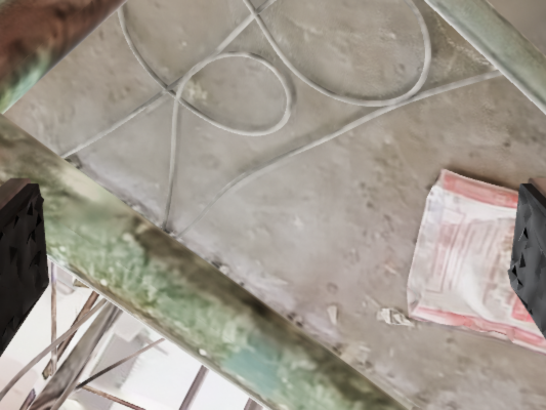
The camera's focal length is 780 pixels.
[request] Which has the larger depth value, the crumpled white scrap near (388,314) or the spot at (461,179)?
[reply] The crumpled white scrap near (388,314), I'd say.
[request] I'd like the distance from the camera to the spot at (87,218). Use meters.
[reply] It's about 0.345 m away.
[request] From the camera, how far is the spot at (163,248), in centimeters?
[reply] The spot at (163,248) sits about 35.7 cm away.
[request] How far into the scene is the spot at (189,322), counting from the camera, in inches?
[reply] It's about 14.0 in away.
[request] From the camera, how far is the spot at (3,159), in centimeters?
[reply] Close to 33.7 cm.
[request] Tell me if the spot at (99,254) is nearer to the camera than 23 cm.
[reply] no
